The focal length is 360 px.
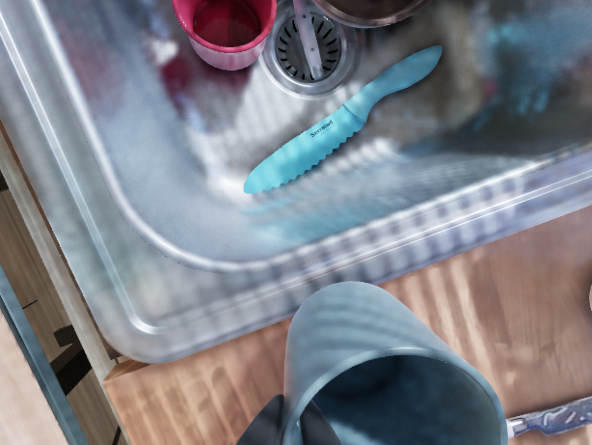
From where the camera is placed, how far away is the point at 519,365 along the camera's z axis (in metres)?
0.278

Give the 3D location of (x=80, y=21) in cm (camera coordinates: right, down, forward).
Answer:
(-15.1, -14.1, 25.0)

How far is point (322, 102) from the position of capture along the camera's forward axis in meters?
0.418

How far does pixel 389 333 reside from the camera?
0.137 m

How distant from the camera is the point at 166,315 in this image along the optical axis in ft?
0.789

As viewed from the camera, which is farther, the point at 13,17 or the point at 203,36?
the point at 203,36

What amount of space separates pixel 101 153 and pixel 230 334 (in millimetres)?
143

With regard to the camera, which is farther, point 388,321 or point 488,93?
point 488,93

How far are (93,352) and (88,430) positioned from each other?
123.6 cm

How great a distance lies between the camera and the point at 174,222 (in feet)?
0.881

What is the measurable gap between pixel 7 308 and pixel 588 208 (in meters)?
0.542

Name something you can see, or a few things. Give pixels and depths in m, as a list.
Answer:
- utensil [300, 5]: 0.394 m
- blue knife [292, 159]: 0.409 m

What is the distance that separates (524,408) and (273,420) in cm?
25.4

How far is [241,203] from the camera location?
0.401 meters

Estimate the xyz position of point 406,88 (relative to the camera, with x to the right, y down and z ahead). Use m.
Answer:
(0.132, -0.160, 0.423)

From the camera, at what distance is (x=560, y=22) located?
31.3cm

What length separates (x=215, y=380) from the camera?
10.34 inches

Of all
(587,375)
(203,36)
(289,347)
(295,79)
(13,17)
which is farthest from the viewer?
(295,79)
